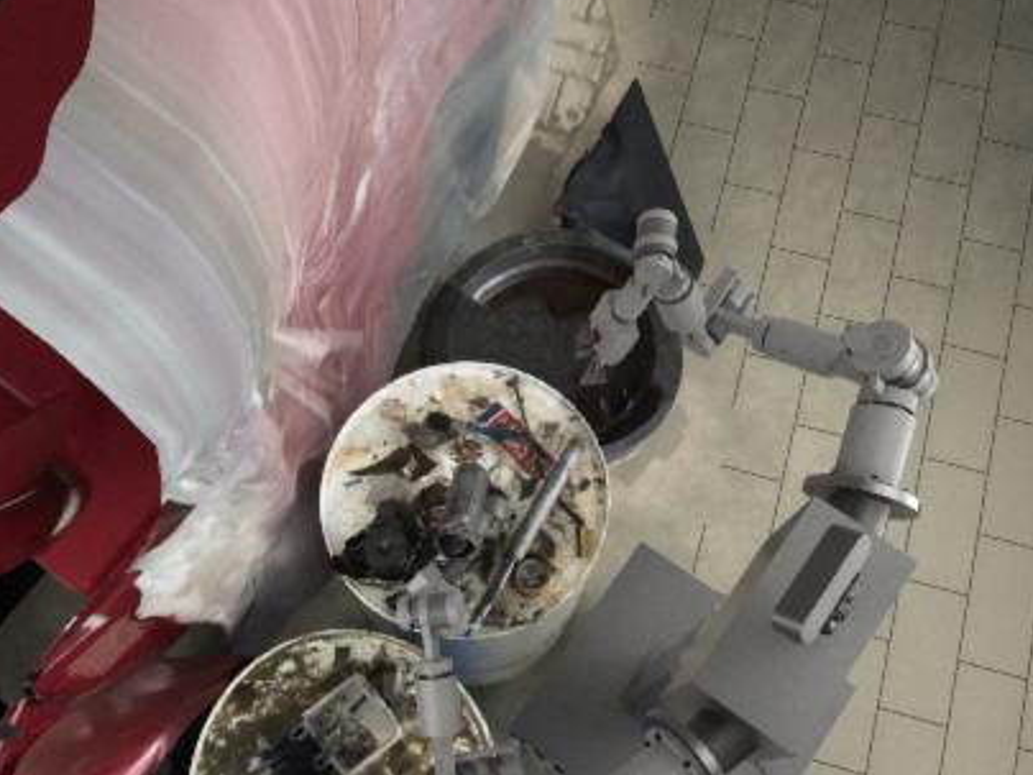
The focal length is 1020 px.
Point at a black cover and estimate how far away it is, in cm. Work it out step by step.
Pixel: (402, 533)
Endpoints: (362, 585), (417, 514)
Span in pixels = sqrt((417 - 362)^2 + (585 - 514)^2) = 90 px
Physical span: about 17.9 cm
Distance from the camera = focal length * physical span / span in pixels = 1020 * 17.9 / 90 = 202.9 cm
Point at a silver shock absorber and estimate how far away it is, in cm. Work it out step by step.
Pixel: (538, 517)
Endpoints: (465, 636), (584, 432)
Span in pixels = sqrt((584 - 465)^2 + (636 - 432)^2) = 236 px
Physical span: about 48.5 cm
Distance from the camera = focal length * physical span / span in pixels = 1020 * 48.5 / 236 = 209.6 cm
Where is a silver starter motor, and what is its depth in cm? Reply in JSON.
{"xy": [464, 530], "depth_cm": 193.2}
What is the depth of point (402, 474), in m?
2.121
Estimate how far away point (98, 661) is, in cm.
197.8
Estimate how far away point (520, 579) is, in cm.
203.5
